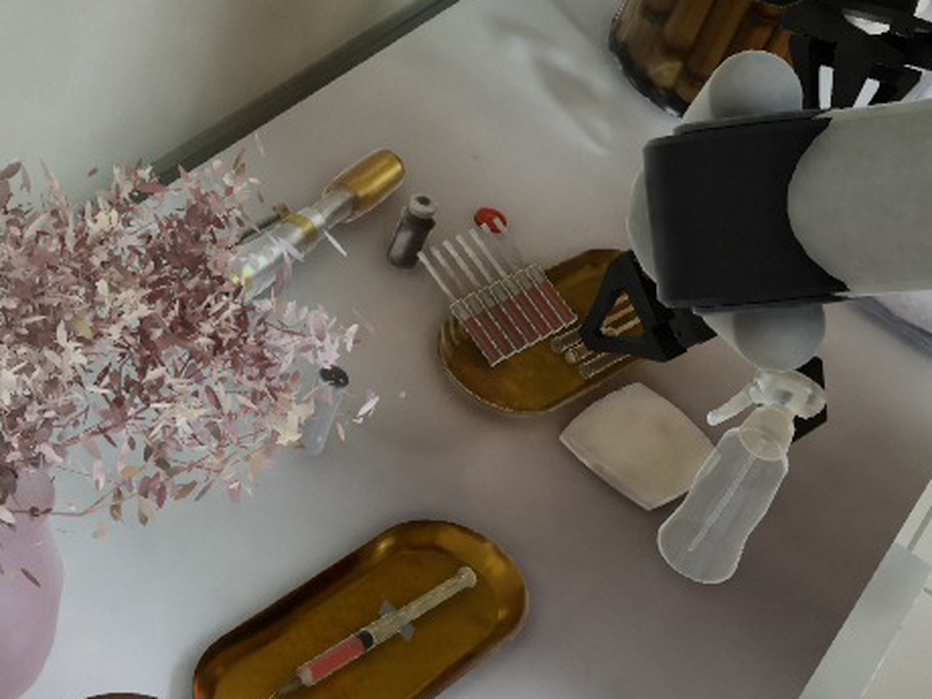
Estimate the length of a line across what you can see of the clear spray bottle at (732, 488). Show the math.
True size ≈ 4.3 cm
Endpoints: (699, 471), (767, 507)
Size in the image = √((767 − 699)² + (507 − 471)²) = 77 px
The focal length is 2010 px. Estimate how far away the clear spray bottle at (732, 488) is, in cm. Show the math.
Distance from the camera = focal length × true size ÷ size in the image = 2010 × 4.3 ÷ 77 = 112.2 cm
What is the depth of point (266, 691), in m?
0.967
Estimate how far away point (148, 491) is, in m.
0.854
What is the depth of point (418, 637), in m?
1.030
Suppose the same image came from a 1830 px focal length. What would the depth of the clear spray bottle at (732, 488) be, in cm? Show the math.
Distance from the camera = focal length × true size ÷ size in the image = 1830 × 4.3 ÷ 77 = 102.2 cm
